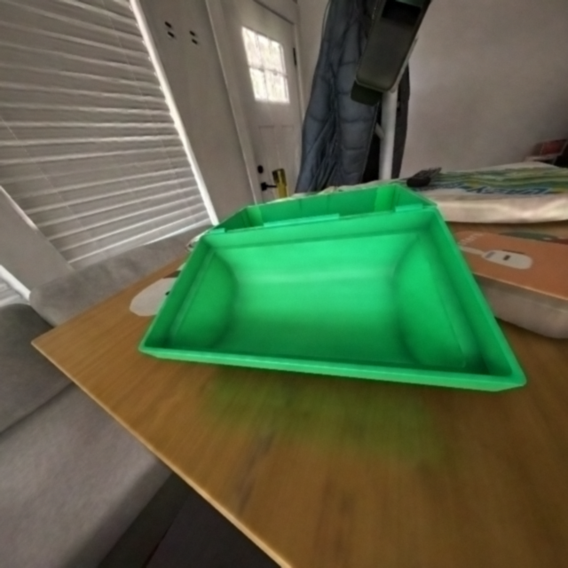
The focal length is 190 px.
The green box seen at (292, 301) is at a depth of 13 cm.
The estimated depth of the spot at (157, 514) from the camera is 60 cm.
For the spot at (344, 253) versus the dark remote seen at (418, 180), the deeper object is the dark remote seen at (418, 180).
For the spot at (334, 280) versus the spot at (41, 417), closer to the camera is the spot at (334, 280).
